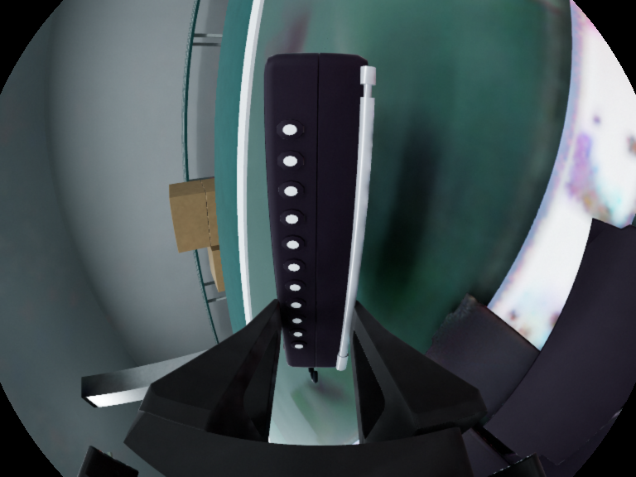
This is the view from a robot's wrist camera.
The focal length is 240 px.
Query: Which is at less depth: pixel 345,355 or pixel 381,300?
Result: Pixel 345,355.
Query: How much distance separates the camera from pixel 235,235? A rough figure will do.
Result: 56 centimeters.
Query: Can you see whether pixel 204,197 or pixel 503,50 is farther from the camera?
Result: Pixel 204,197.
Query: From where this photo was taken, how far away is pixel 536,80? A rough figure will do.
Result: 6 centimeters.
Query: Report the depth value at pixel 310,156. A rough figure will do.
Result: 7 centimeters.
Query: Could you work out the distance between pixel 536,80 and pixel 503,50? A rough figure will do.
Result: 2 centimeters.
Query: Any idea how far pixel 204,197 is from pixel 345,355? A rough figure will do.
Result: 188 centimeters.
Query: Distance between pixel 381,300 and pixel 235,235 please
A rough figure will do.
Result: 45 centimeters.
